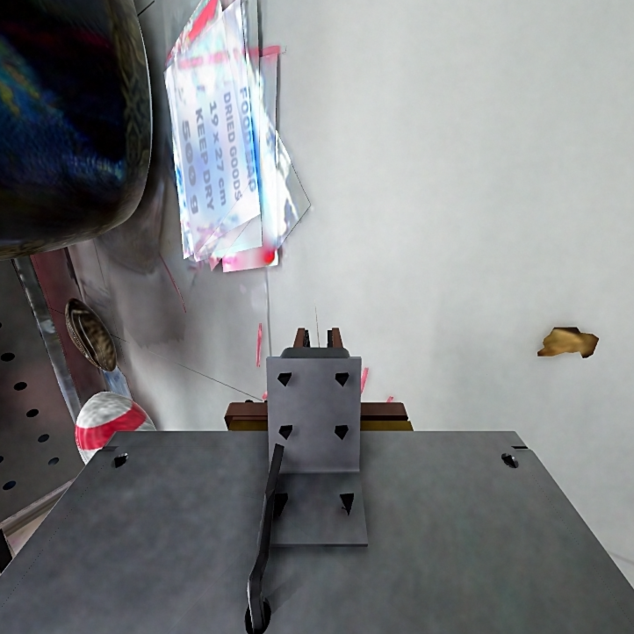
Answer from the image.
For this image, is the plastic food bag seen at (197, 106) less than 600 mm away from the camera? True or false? True
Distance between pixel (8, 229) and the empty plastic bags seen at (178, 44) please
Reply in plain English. Around 328 mm, point to point.
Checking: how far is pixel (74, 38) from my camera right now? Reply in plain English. It's 266 mm away.
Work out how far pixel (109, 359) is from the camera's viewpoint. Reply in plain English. 725 mm, roughly.
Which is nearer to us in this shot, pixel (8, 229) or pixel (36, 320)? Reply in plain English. Pixel (8, 229) is the nearer one.
